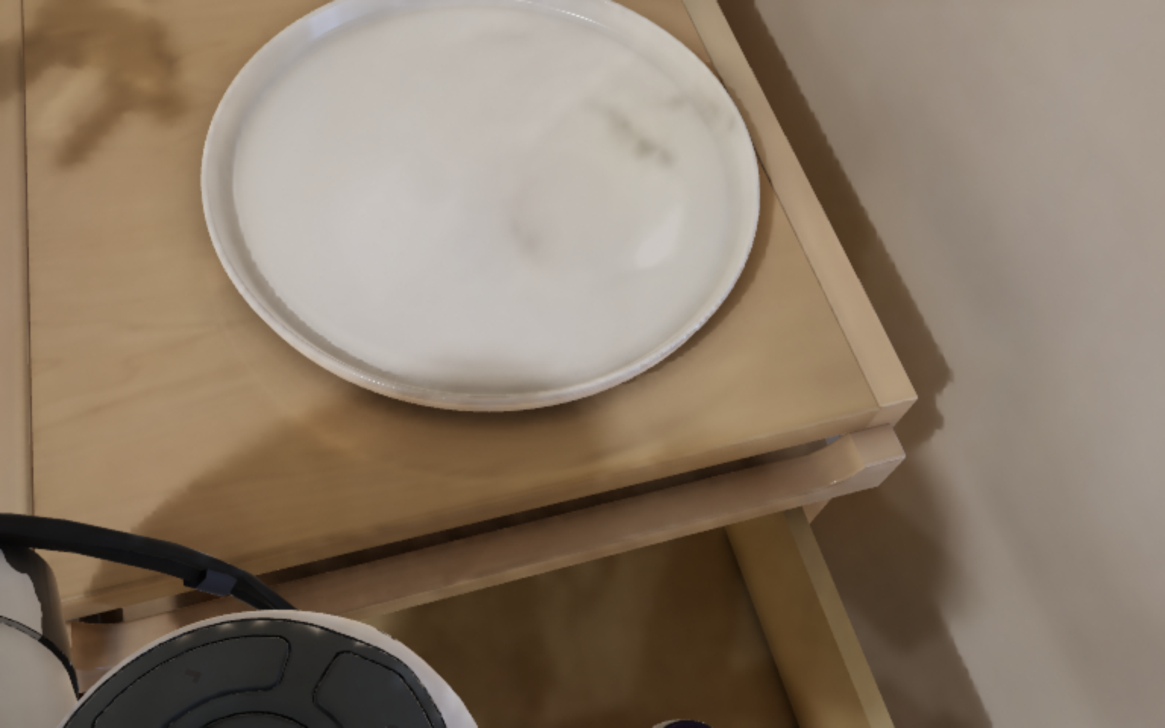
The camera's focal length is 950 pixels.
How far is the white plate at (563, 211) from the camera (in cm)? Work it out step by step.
Physical size ≈ 26.2 cm
Edge pixels: (203, 205), (759, 205)
Apparent size = 759 - 203 = 556 px
Depth = focal length * physical size / apparent size = 950 * 26.2 / 556 = 44.8 cm
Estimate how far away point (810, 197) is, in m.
0.488
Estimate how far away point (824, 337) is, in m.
0.449
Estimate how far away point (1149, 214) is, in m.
0.423
